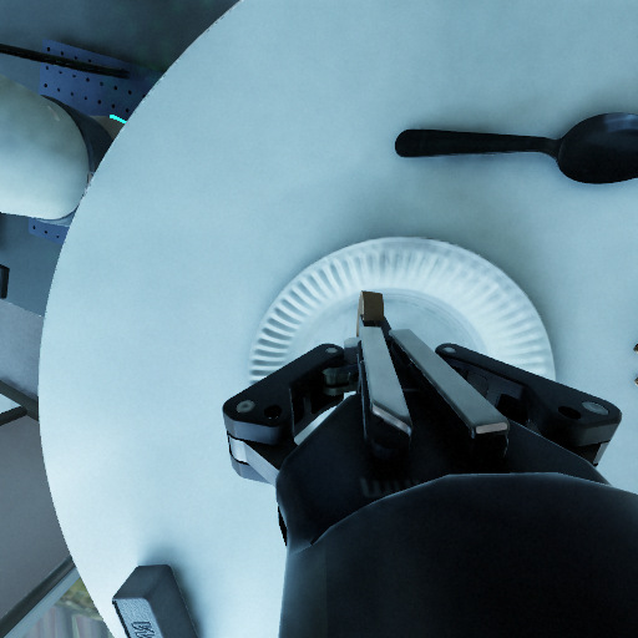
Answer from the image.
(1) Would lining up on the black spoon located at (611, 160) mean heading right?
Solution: Yes.
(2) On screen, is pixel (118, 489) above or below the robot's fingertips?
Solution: Below.
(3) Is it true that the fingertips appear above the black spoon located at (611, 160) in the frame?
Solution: No.
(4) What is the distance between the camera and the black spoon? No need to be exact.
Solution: ~17 cm.
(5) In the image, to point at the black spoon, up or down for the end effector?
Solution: Up.
